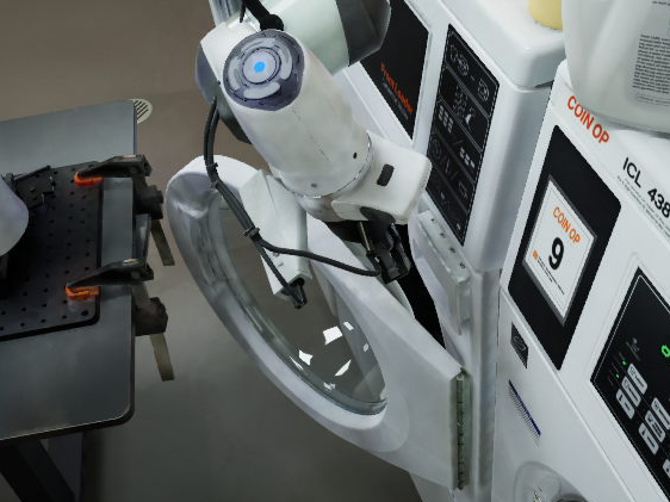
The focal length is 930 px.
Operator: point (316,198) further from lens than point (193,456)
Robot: no
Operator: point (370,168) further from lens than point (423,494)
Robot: no
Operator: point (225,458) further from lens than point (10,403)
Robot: yes
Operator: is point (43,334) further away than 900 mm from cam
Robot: yes
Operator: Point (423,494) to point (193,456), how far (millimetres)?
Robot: The distance is about 504 mm.
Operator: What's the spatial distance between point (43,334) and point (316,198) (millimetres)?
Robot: About 475 mm apart.
